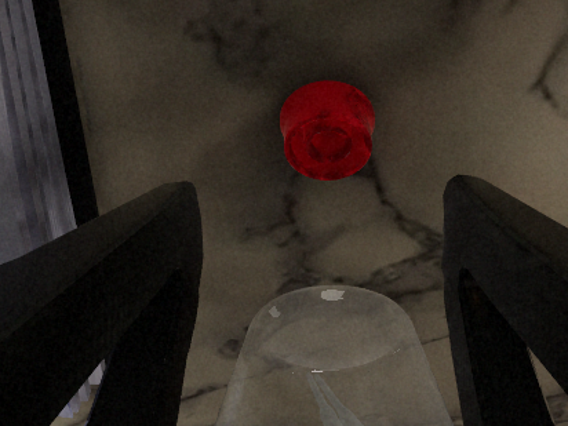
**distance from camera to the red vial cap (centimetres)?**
9.7 centimetres

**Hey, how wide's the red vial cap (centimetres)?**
1.7 centimetres

